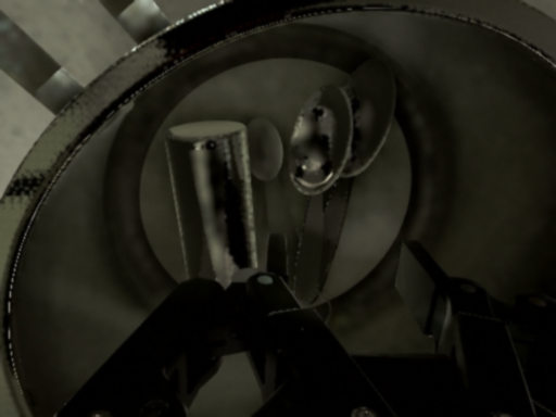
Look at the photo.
To grasp the point at (462, 189), the jaws have to slide right.
The gap between the jaw tips and the point at (63, 42) is about 140 mm.
In camera coordinates, the point at (413, 159) has a depth of 192 mm.
The lateral move that lines the hand up with the point at (413, 159) is 40 mm right.
Along the tool axis, the point at (462, 189) sits beyond the tool tip by 17 mm.
